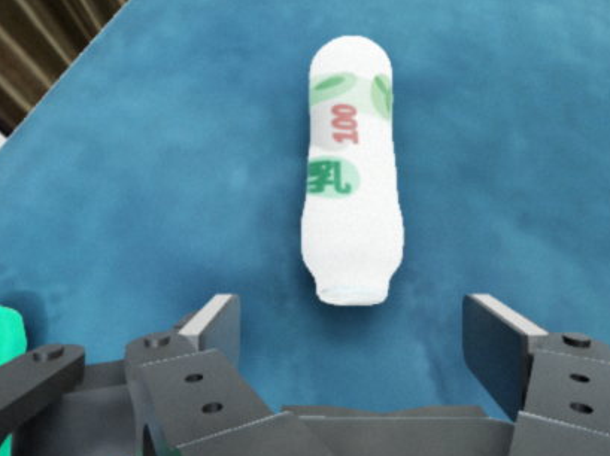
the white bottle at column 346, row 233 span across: 3.2 centimetres
